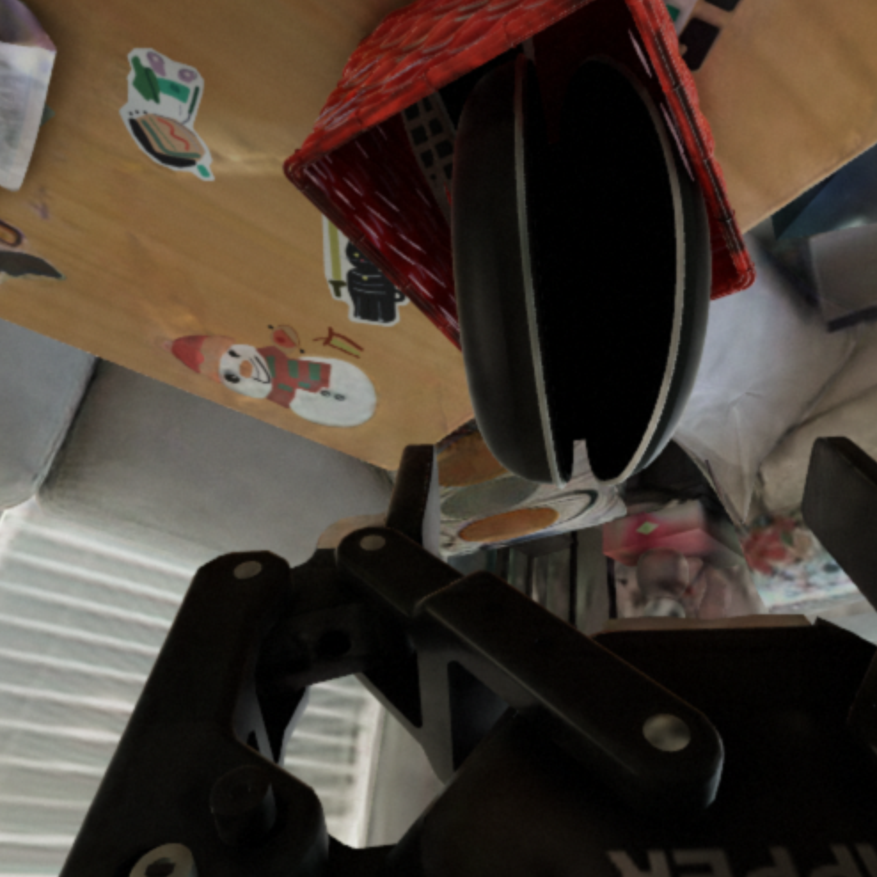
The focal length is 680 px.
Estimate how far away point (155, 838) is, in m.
0.064
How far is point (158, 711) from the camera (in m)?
0.078
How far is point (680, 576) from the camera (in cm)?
160.7
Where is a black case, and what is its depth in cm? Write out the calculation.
Location: (608, 354)
Endpoints: (581, 62), (581, 439)
Size in the image = 439 − 62 = 377 px
Real size ≈ 14.6 cm
Depth = focal length × real size / size in the image = 680 × 14.6 / 377 = 26.3 cm
